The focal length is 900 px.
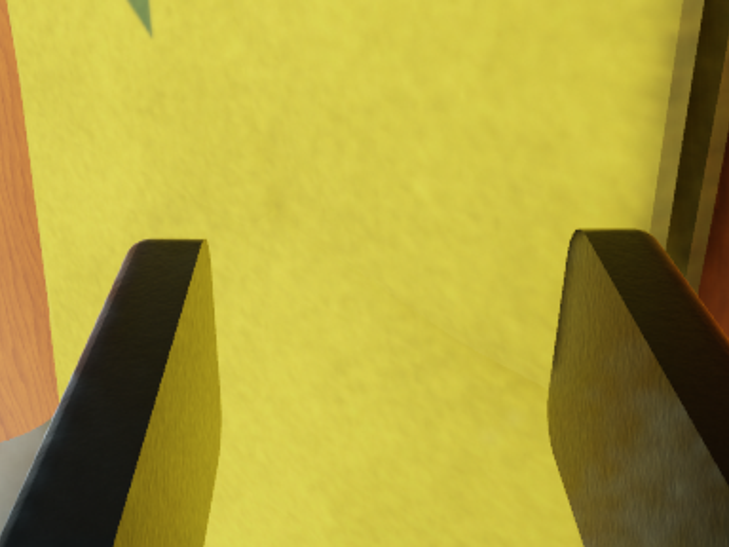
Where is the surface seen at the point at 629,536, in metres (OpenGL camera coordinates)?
(0.018, -0.018, -0.061)

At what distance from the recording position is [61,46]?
0.193 metres

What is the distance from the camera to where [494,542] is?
15.2 cm

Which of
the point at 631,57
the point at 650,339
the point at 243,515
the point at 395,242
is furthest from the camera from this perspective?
the point at 243,515

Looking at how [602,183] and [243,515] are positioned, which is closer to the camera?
[602,183]

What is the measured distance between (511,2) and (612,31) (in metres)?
0.014

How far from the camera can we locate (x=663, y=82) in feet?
0.318

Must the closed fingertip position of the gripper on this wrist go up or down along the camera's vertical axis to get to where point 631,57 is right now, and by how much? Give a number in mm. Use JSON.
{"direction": "up", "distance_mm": 28}

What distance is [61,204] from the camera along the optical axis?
0.217 m

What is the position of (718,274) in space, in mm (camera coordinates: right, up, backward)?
(47, 0, -121)

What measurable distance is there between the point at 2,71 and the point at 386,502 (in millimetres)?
152

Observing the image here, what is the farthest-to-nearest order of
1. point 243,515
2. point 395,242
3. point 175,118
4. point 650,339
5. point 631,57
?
point 243,515 → point 175,118 → point 395,242 → point 631,57 → point 650,339

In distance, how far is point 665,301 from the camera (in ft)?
0.204

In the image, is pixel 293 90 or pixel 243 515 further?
pixel 243 515

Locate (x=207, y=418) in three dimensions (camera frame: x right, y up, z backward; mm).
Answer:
(-13, -12, -74)

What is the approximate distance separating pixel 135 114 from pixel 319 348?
0.062 m

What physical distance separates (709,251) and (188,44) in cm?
9.6

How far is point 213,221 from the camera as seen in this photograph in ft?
0.580

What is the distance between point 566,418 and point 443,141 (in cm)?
5.7

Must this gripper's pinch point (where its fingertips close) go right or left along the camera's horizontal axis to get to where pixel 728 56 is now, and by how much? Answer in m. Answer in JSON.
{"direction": "right", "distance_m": 0.040}

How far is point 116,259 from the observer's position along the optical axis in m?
0.207

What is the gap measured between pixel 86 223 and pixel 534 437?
0.404 feet

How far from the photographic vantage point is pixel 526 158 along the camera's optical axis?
0.115 m

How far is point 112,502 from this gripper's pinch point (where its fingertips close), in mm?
39

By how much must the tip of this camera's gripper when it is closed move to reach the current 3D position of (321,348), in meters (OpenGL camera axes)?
(-0.010, -0.009, -0.086)

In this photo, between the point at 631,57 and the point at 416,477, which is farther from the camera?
the point at 416,477

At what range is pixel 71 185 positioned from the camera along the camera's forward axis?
0.690 ft
